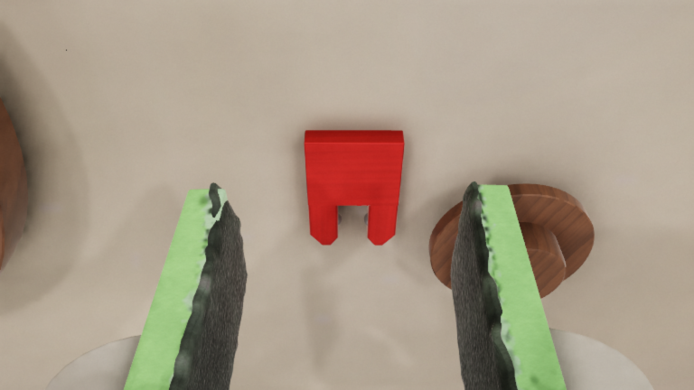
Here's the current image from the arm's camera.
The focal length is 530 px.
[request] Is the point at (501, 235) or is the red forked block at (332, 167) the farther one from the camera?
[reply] red forked block at (332, 167)
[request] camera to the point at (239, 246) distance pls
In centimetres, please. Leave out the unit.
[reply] 9.3
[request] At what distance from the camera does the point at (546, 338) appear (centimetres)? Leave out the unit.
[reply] 6.6
